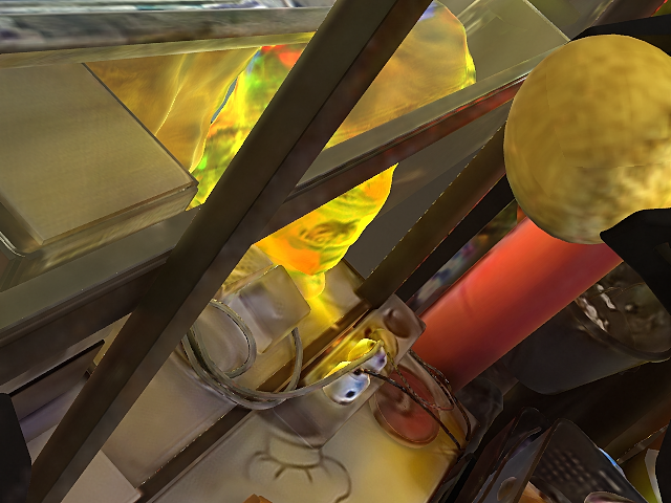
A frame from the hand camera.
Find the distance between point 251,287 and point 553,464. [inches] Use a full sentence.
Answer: A straight line from point 251,287 to point 553,464 would be 16.0 inches long.
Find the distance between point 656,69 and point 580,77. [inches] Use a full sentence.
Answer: A straight line from point 656,69 to point 580,77 would be 0.7 inches long.
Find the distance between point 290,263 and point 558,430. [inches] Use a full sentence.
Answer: A straight line from point 290,263 to point 558,430 would be 13.4 inches long.
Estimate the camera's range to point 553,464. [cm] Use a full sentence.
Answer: The z-distance from the camera to point 553,464 is 83.5 centimeters.
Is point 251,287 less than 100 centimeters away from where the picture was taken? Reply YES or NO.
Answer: YES.
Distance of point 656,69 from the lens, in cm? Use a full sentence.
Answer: The depth of point 656,69 is 18.3 centimeters.
